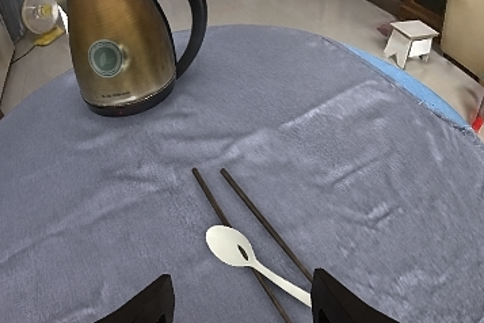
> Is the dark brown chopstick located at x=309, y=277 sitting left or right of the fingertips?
right
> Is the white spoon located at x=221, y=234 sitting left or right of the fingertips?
left
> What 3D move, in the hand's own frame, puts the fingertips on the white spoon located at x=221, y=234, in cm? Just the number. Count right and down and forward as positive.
-2.4, 9.8, 17.5
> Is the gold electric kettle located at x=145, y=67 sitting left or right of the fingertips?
left
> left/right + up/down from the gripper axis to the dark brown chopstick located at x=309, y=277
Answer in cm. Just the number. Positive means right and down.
6.2, 12.3
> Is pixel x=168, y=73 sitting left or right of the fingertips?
left
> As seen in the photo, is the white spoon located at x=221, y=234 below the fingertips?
no
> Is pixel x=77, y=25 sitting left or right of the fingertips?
left
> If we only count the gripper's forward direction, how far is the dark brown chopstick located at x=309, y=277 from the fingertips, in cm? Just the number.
13.7
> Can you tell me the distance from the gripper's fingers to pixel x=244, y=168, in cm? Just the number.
26.9
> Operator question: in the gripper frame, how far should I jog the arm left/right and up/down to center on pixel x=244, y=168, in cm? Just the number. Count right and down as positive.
-0.1, 6.3
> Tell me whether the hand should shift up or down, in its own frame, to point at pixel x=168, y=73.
up
